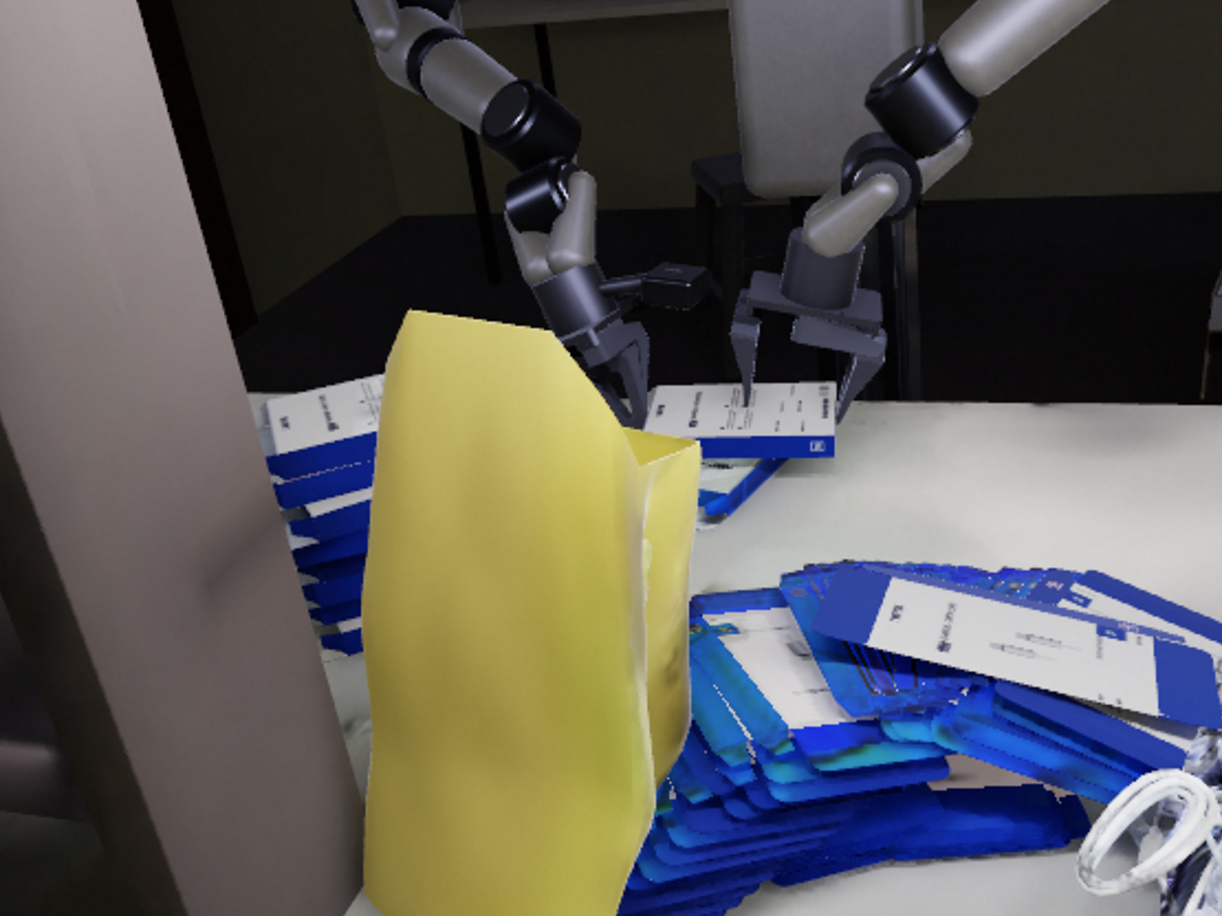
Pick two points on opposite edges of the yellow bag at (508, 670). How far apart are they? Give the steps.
Real size ~ 16.1 cm
Opposite edges: (365, 665), (689, 677)
Size in the image = sqrt((689 - 365)**2 + (677 - 665)**2) = 324 px
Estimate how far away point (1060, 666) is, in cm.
74.2
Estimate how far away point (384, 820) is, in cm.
71.8
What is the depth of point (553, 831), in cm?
64.8
